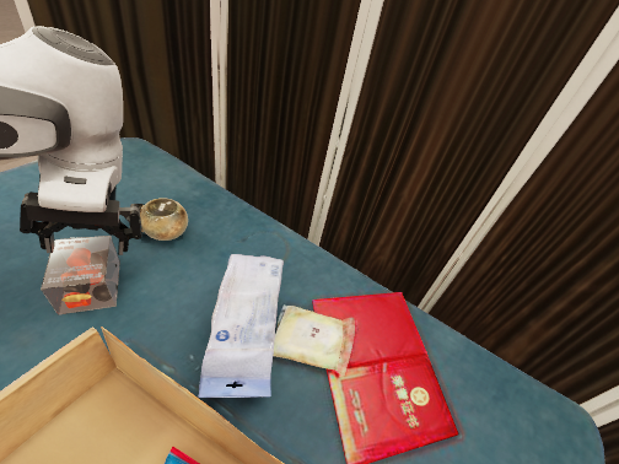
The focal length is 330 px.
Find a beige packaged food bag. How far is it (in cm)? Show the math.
Pixel: (294, 340)
Endpoints: (309, 364), (319, 314)
Size in pixels = sqrt((319 - 309)**2 + (364 - 314)**2) = 51 px
Physical size ~ 9.8 cm
Depth = focal length * physical size / size in pixels = 330 * 9.8 / 51 = 63.4 cm
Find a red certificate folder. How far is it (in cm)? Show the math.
Pixel: (387, 352)
Endpoints: (353, 296), (403, 452)
Size in pixels = sqrt((403 - 353)**2 + (452 - 296)**2) = 164 px
Physical size ~ 31.0 cm
Depth = focal length * physical size / size in pixels = 330 * 31.0 / 164 = 62.4 cm
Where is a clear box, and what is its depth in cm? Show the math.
Pixel: (75, 268)
Endpoints: (75, 237), (85, 310)
Size in pixels = sqrt((85 - 75)**2 + (310 - 237)**2) = 74 px
Physical size ~ 13.3 cm
Depth = focal length * physical size / size in pixels = 330 * 13.3 / 74 = 59.3 cm
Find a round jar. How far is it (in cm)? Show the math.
Pixel: (160, 221)
Endpoints: (163, 197), (163, 240)
Size in pixels = 240 - 197 = 43 px
Physical size ~ 9.3 cm
Depth = focal length * physical size / size in pixels = 330 * 9.3 / 43 = 71.4 cm
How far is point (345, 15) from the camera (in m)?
0.797
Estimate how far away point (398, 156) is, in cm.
95.0
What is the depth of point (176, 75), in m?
1.069
